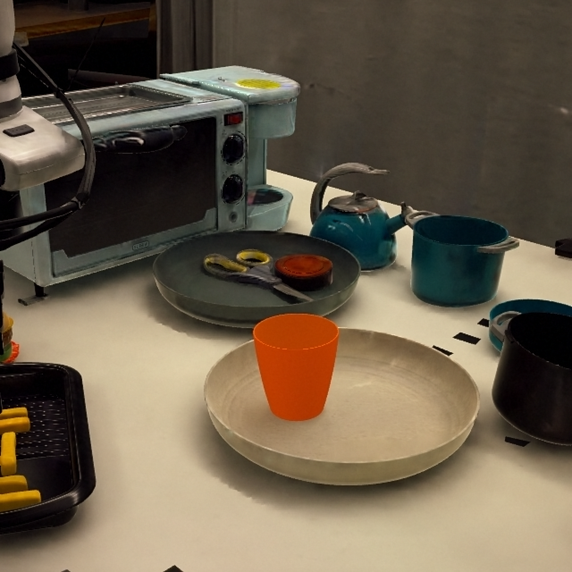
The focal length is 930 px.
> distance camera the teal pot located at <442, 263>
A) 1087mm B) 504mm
A) 1087mm
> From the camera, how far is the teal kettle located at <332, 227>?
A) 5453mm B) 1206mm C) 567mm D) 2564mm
B) 1206mm
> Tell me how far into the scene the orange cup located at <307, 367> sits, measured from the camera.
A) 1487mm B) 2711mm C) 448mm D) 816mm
D) 816mm
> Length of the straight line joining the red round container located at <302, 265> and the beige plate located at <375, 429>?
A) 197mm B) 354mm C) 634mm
B) 354mm
